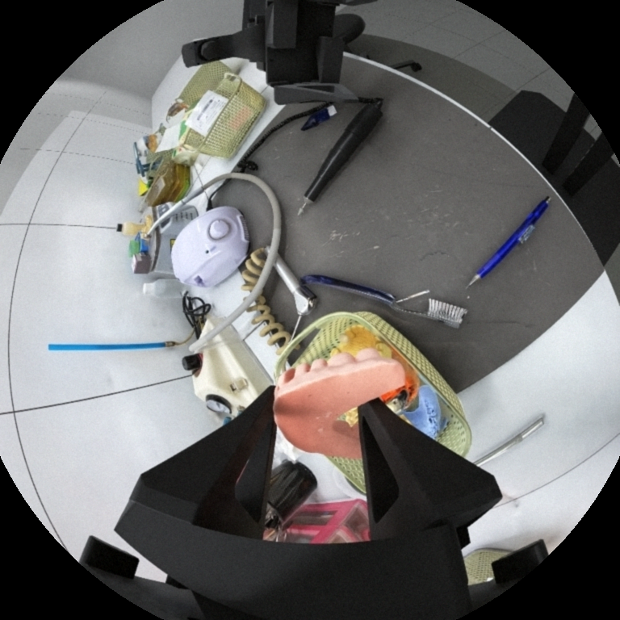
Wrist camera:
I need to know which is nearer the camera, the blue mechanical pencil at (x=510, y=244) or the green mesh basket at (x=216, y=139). blue mechanical pencil
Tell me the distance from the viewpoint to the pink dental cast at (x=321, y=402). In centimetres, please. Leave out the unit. 8.5
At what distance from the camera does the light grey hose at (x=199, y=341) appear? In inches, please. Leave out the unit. 12.1
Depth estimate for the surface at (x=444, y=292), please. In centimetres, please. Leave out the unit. 20.9
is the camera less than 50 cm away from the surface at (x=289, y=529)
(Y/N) Y
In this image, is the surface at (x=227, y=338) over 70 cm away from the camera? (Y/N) N
